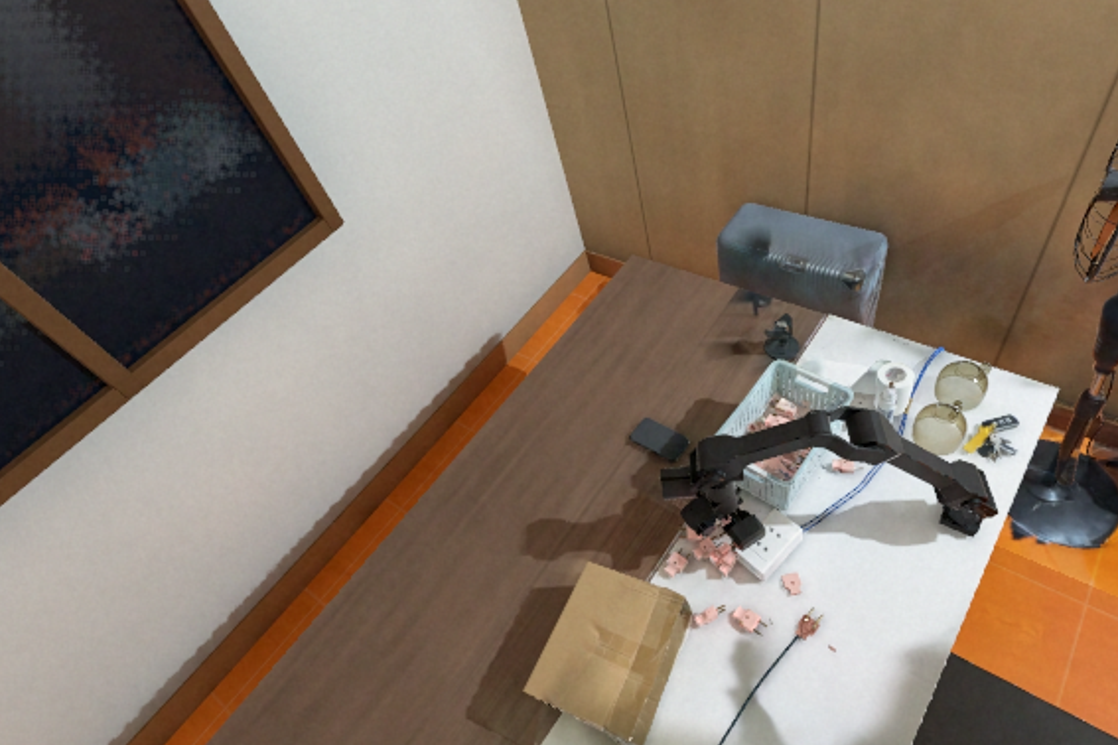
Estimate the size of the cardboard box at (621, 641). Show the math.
Real span ≈ 25.4 cm
Opposite edges: (582, 721), (651, 583)
Span in the image = √((651 − 582)² + (721 − 583)²) = 154 px
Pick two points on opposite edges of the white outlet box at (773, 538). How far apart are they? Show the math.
Real span ≈ 12.8 cm
Opposite edges: (747, 568), (791, 520)
Span in the image = √((791 − 747)² + (568 − 520)²) = 65 px
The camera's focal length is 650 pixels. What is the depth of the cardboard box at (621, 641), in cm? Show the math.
Distance = focal length × real span / span in the image = 650 × 25.4 / 154 = 107.2 cm
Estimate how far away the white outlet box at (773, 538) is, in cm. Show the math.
Distance = focal length × real span / span in the image = 650 × 12.8 / 65 = 128.0 cm
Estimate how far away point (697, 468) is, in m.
1.155
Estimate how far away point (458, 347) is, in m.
2.462
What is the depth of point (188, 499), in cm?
179.3
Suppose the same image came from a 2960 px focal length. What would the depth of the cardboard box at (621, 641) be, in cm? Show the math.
Distance = focal length × real span / span in the image = 2960 × 25.4 / 154 = 488.2 cm
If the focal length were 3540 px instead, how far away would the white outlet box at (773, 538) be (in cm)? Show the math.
Distance = focal length × real span / span in the image = 3540 × 12.8 / 65 = 697.1 cm
